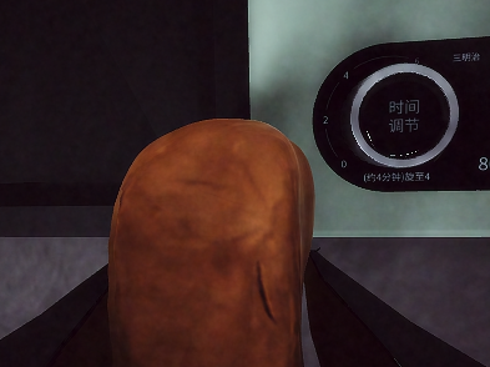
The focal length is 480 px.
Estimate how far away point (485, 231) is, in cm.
16.6
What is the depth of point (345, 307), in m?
0.10
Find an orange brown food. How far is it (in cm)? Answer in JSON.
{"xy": [231, 295], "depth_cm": 9.9}
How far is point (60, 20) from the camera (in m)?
0.19
